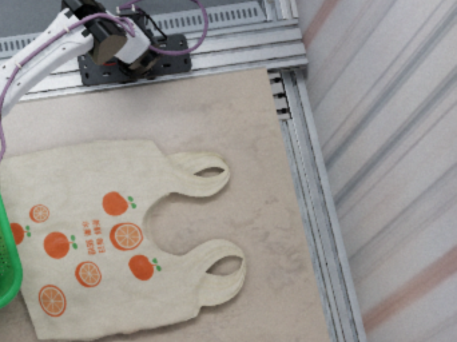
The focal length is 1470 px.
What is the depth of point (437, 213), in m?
2.19
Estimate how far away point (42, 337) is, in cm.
248.9
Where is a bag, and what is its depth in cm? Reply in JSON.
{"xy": [104, 202], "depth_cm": 253.9}
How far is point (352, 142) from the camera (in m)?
2.52
